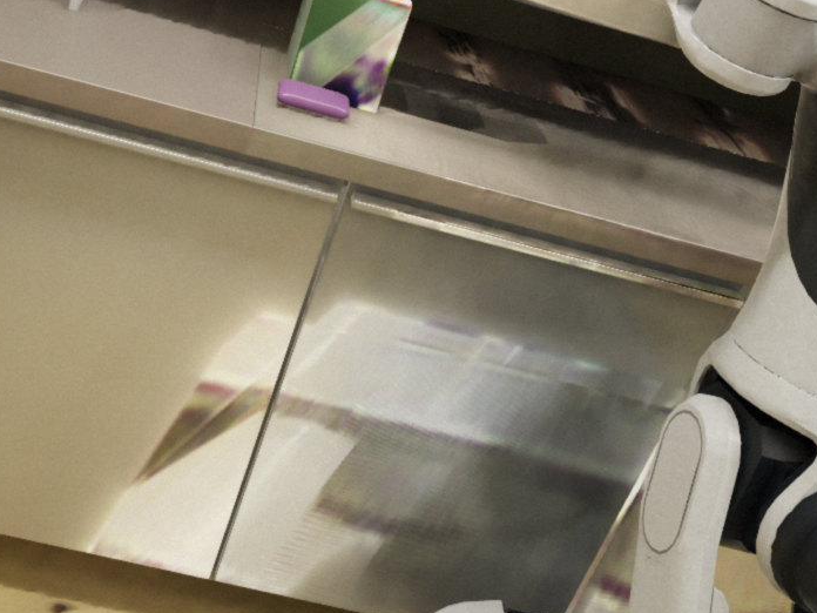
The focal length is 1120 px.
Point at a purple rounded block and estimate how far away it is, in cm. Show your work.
Location: (295, 95)
Edges: (277, 89), (349, 109)
Span in pixels = sqrt((349 - 277)**2 + (109 - 89)**2) = 75 px
True span ~ 9.9 cm
Depth = focal length * true span / span in pixels = 1120 * 9.9 / 75 = 147.8 cm
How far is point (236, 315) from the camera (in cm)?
153.6
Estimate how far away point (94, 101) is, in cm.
136.8
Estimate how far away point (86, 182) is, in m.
1.449
